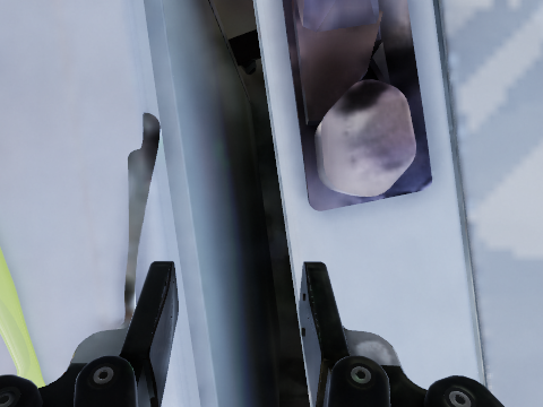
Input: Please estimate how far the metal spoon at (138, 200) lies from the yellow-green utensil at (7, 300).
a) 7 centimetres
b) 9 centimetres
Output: b
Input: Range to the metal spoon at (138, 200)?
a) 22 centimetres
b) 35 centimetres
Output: a
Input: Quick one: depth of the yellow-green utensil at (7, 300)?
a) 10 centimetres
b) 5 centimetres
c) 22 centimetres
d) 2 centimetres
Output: c
